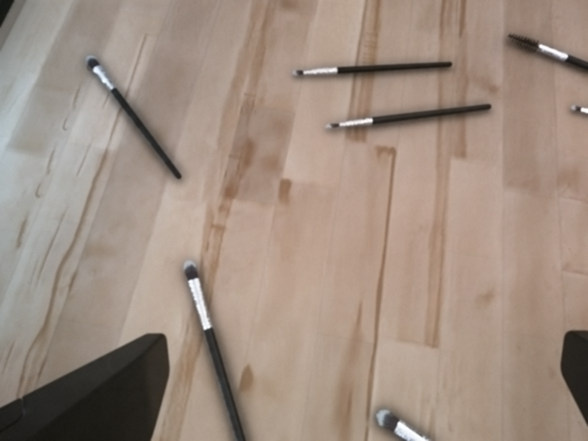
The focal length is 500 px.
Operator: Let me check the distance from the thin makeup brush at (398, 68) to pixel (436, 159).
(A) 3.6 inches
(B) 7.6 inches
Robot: (A) 3.6 inches
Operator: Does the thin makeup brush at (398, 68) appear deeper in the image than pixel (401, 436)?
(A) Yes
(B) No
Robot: (A) Yes
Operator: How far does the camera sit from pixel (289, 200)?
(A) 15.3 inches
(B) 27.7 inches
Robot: (A) 15.3 inches
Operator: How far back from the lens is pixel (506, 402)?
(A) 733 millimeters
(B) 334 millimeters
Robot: (B) 334 millimeters
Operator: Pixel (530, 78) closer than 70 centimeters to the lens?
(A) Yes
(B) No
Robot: (A) Yes
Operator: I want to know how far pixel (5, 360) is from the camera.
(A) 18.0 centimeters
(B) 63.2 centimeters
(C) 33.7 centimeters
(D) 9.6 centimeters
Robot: (C) 33.7 centimeters
